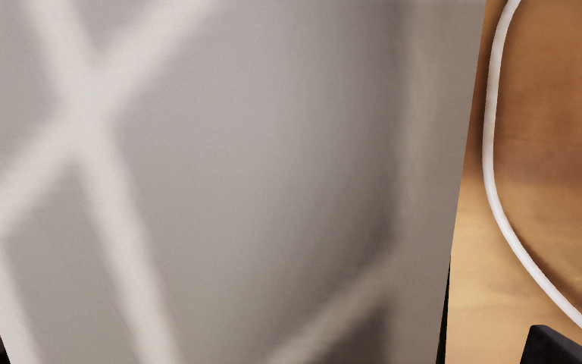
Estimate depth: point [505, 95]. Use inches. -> I'd estimate 10.6 inches.
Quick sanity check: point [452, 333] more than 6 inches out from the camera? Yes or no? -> yes
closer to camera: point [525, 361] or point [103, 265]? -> That's point [103, 265].
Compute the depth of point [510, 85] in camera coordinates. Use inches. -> Somewhere near 10.5 inches.
